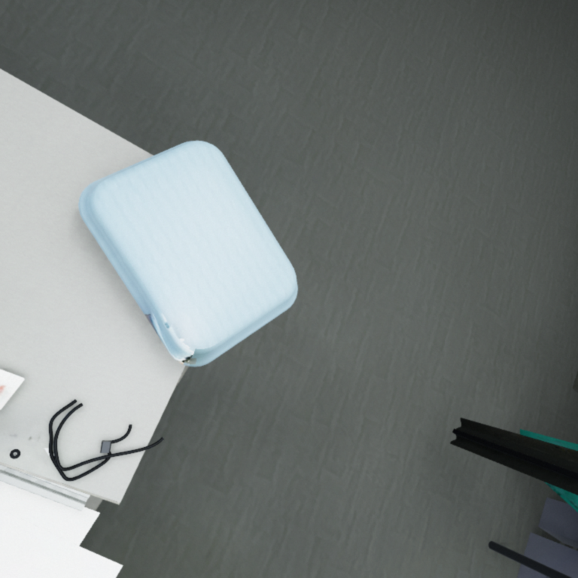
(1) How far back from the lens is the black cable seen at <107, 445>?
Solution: 0.765 metres
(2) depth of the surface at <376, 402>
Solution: 2.135 metres
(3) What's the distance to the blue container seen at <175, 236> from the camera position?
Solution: 0.728 metres
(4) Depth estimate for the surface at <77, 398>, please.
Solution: 0.770 metres
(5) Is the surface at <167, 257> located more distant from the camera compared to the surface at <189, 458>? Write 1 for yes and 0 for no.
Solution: 0
